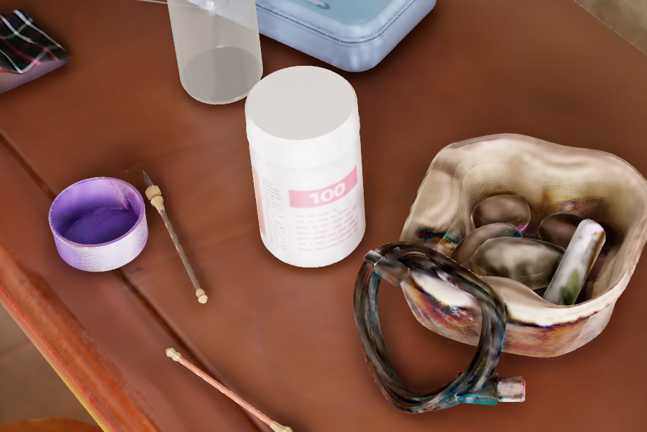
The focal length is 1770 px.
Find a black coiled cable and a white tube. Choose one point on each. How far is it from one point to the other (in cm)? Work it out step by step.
Black coiled cable: pixel (382, 370), depth ≈ 82.1 cm
White tube: pixel (565, 291), depth ≈ 82.2 cm
Gap across the image ≈ 9.3 cm
Depth gap = 82.2 − 82.1 = 0.1 cm
Straight-line distance = √(gap across the image² + depth gap²) = √(9.3² + 0.1²) = 9.3 cm
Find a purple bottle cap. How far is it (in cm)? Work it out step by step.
Position in the image: (106, 230)
Edges: (53, 235), (145, 212)
Size in pixels = √((145 − 53)² + (235 − 212)²) = 95 px
Real size ≈ 4.7 cm
Distance from the camera = focal length × real size / size in pixels = 1770 × 4.7 / 95 = 87.6 cm
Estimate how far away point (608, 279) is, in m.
0.837
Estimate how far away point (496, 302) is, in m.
0.797
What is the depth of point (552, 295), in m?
0.823
